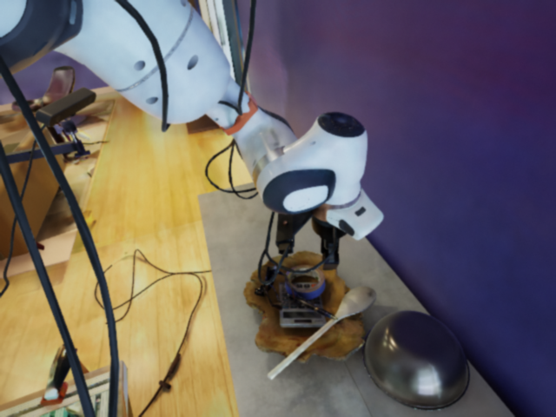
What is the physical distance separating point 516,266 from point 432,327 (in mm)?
197

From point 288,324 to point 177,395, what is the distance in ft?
3.277

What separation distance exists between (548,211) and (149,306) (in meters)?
1.823

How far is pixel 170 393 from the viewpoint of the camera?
143.4 centimetres

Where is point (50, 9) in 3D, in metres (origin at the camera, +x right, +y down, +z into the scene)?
(-0.132, -0.116, 0.197)

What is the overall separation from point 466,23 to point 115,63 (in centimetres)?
47.4

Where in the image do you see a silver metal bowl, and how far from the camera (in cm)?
[425,351], 60.1 cm

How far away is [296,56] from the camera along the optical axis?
3.720 ft

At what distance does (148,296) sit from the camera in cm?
189.9

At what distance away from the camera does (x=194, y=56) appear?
1.011 feet

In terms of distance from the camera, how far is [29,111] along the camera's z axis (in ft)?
0.596

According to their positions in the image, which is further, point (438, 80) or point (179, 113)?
point (438, 80)

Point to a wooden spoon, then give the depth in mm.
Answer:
[357,304], 729 mm

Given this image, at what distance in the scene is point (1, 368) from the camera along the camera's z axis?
1614 mm

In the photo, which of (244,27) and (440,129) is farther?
(244,27)

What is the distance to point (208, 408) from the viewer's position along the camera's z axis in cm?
136.6

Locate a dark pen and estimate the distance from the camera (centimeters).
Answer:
(304, 302), 74.3 centimeters

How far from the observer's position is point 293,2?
3.423 feet

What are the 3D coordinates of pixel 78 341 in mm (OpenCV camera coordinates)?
(-995, 665, 1696)

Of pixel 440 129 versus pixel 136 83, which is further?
pixel 440 129
